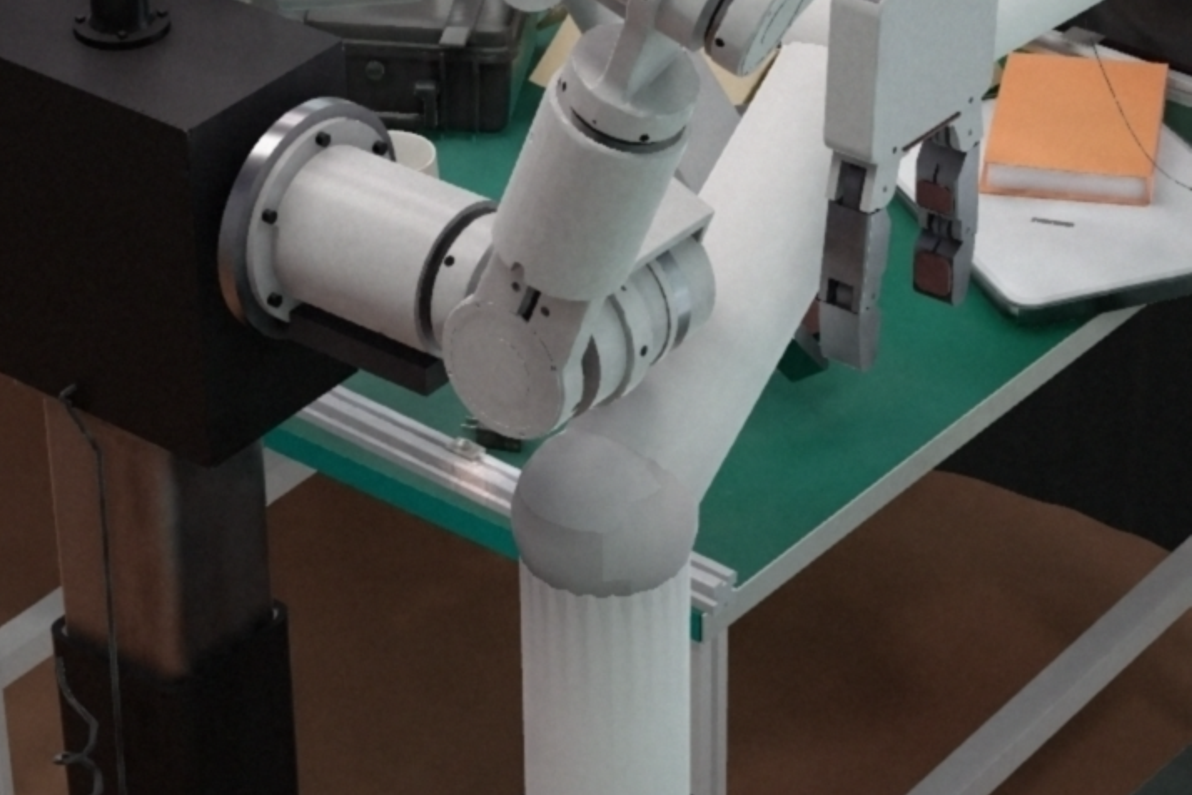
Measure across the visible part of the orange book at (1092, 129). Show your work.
Actual size: about 15.6 cm
Edges: (991, 122), (1160, 135)
Size in the image = sqrt((1160 - 991)^2 + (135 - 122)^2) = 169 px
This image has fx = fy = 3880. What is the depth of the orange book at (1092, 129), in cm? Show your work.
Distance from the camera = focal length * actual size / size in the image = 3880 * 15.6 / 169 = 358.2 cm
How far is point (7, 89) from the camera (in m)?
2.772
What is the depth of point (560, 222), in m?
2.416
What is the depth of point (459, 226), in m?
2.640
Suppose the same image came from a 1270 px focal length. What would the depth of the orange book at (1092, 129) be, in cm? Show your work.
Distance from the camera = focal length * actual size / size in the image = 1270 * 15.6 / 169 = 117.2 cm
